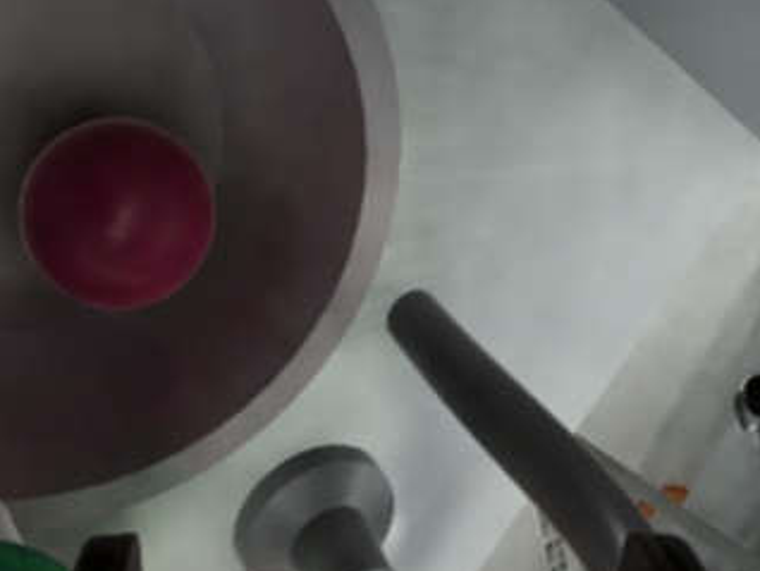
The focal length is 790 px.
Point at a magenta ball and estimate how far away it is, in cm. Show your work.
Pixel: (139, 192)
Edges: (19, 215), (215, 215)
Span in pixels = 215 - 19 = 196 px
Physical span: about 4.7 cm
Depth = focal length * physical span / span in pixels = 790 * 4.7 / 196 = 18.9 cm
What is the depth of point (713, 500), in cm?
131.6
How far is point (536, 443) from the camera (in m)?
0.170
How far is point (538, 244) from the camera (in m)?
0.241
